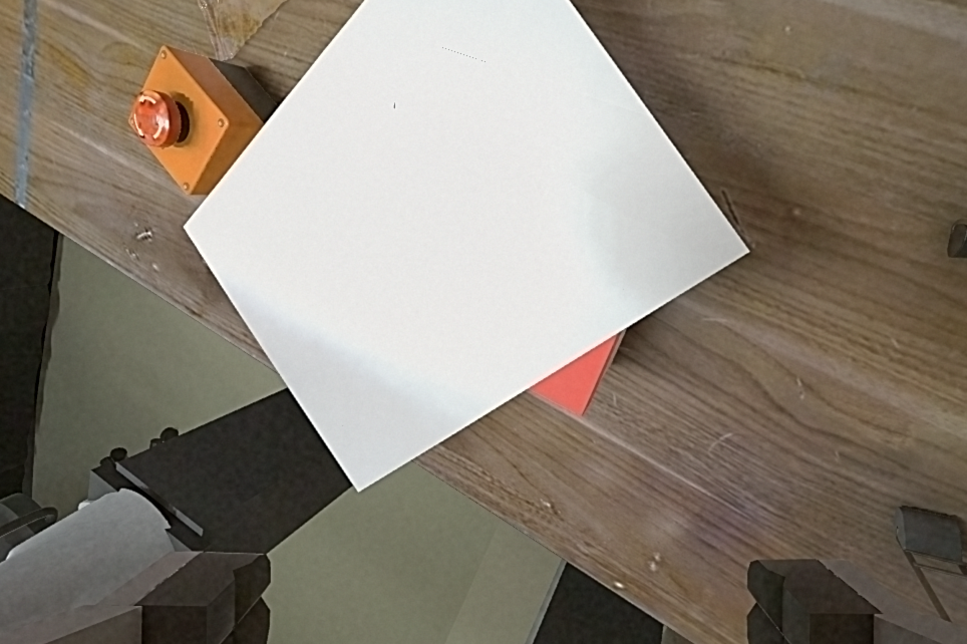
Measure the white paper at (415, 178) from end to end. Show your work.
Real size ≈ 21.6 cm
Edge pixels: (323, 51), (554, 372)
Size in the image = √((554 − 323)² + (372 − 51)²) = 395 px
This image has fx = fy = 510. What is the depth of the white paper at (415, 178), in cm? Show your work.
Distance = focal length × real size / size in the image = 510 × 21.6 / 395 = 27.9 cm
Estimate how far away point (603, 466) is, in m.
0.356
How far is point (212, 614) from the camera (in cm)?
6.7
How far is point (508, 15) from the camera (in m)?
0.239
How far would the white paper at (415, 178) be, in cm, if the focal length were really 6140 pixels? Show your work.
Distance = focal length × real size / size in the image = 6140 × 21.6 / 395 = 335.8 cm
